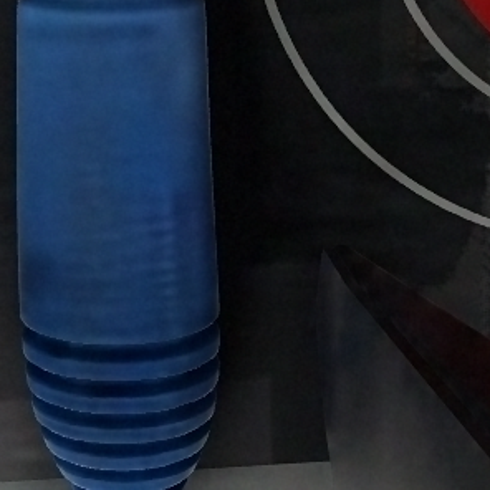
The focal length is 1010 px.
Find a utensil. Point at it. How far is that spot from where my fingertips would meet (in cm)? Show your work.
Where the fingertips would meet: at (139, 275), depth ≈ 10.8 cm
Utensil: at (116, 60), depth ≈ 9.9 cm
Ahead = object depth - fingertip depth = 9.9 - 10.8 = -0.9 cm
Right of the fingertips ≈ -0.2 cm
Down from the fingertips ≈ -2.3 cm
Distance = sqrt(ahead^2 + right^2 + down^2) = sqrt((-0.9)^2 + (-0.2)^2 + (-2.3)^2) = 2.5 cm
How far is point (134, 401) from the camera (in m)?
0.111
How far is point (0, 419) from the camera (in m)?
0.131
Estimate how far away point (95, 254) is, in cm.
10.4
